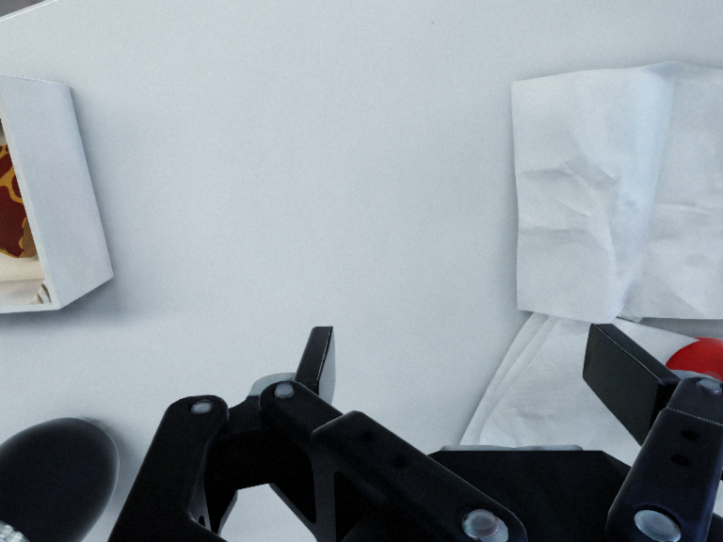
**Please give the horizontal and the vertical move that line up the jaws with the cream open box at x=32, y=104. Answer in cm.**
22.2 cm to the left and 8.0 cm up

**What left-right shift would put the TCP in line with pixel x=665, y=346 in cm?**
18.3 cm to the right

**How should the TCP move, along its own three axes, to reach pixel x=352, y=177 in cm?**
4.2 cm to the left, 3.5 cm up and 16.4 cm forward

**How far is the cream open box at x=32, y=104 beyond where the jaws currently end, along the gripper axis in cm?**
12.4 cm

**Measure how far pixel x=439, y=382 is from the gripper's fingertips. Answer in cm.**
20.2 cm

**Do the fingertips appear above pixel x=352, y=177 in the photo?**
no

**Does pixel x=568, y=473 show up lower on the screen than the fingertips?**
yes

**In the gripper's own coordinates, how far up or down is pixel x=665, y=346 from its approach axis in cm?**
8.3 cm down

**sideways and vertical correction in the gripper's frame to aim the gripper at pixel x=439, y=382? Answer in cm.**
2.5 cm to the right and 12.2 cm down

